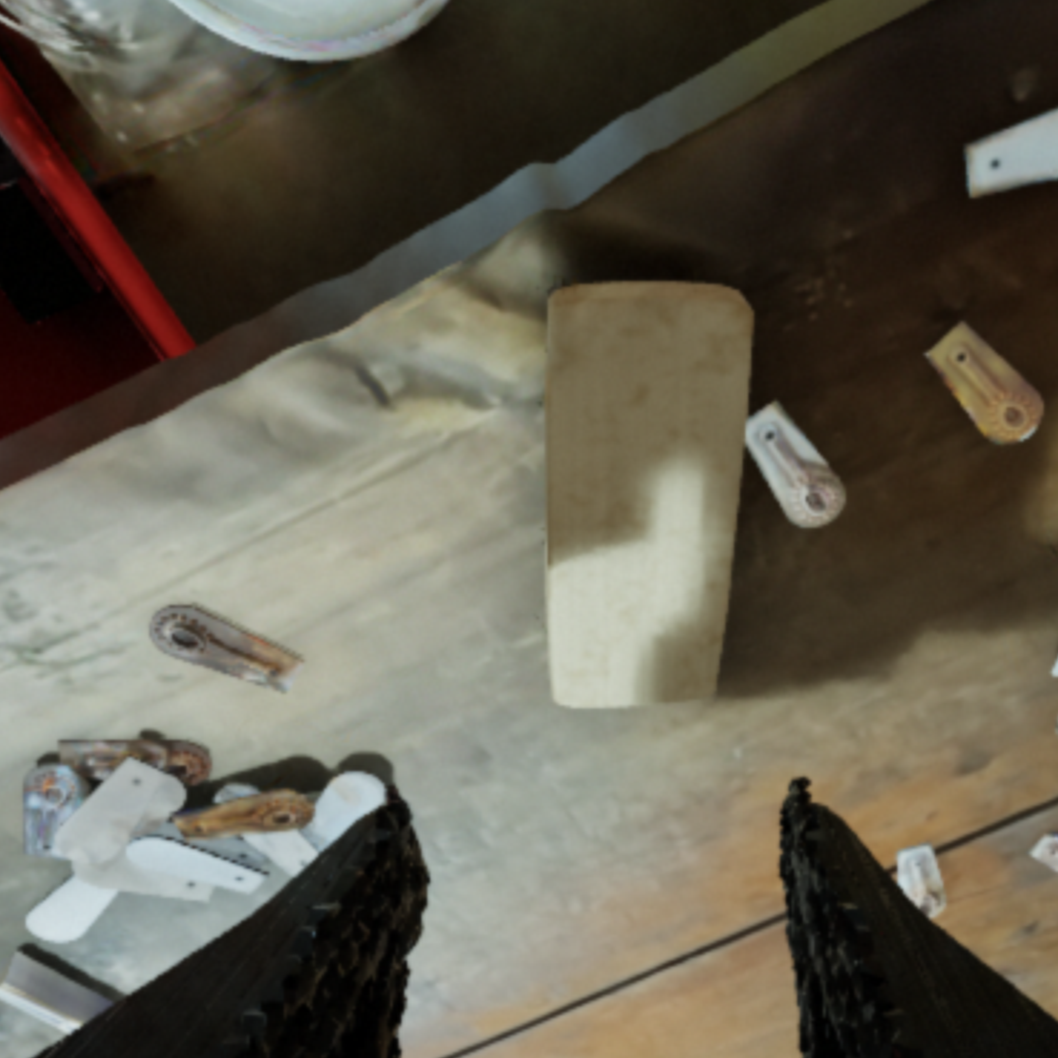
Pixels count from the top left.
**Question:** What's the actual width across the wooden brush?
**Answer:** It measures about 3.1 cm.

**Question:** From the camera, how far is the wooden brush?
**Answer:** Roughly 18.1 cm.

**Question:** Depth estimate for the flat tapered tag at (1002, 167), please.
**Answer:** Its depth is about 18.1 cm.

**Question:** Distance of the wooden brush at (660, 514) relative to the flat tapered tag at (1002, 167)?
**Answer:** It comes to 7.8 cm.

